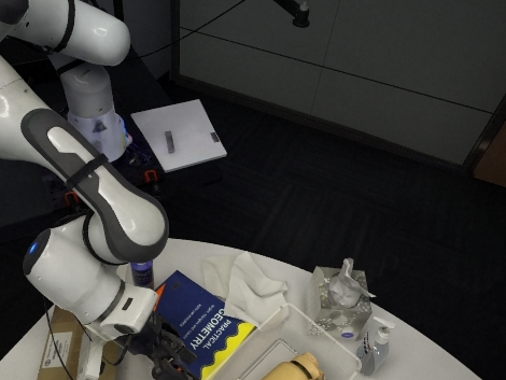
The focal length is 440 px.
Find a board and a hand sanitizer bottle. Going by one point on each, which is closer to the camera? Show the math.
Board: at (173, 130), depth ≈ 132.2 cm
Hand sanitizer bottle: at (376, 348), depth ≈ 90.9 cm
Depths: 90.9 < 132.2
Answer: hand sanitizer bottle
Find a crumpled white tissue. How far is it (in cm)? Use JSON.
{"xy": [262, 301], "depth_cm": 106.9}
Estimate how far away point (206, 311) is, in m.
1.019
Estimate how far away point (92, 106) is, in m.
1.041
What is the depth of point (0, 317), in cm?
180.4
